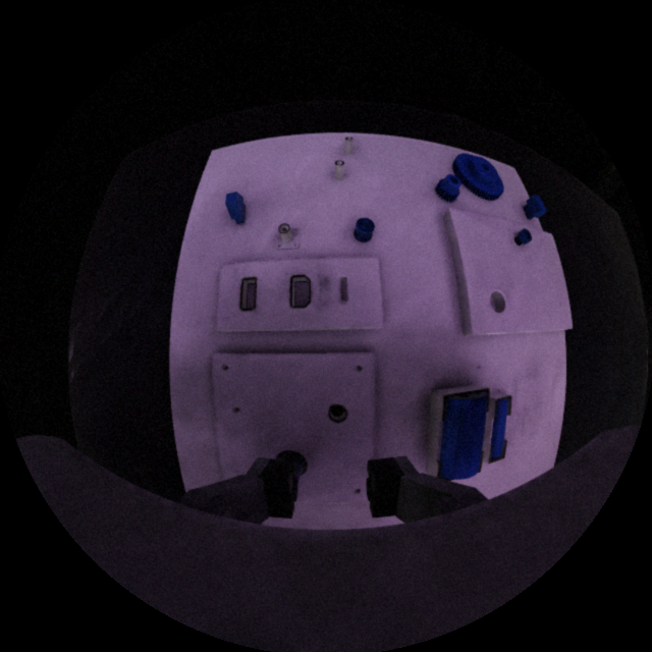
The camera is separated from the small blue gear at pixel 450,192 by 156 mm.
Of the spot at pixel 156,205 and the blue rod at pixel 500,418, the camera is closer to the blue rod at pixel 500,418.
From the lens, the large blue gear at pixel 474,176 is about 160 mm away.
The camera's distance to the spot at pixel 234,195 comes out to 143 mm.
Of the blue block at pixel 234,208 and the spot at pixel 224,511, the one in front from the camera's view is the spot at pixel 224,511.
Between the small blue gear at pixel 450,192 and the blue block at pixel 234,208, the distance is 182 mm.
From where the picture was taken, the spot at pixel 257,167 is about 177 mm away.
The camera's distance to the spot at pixel 358,154 comes out to 176 mm.
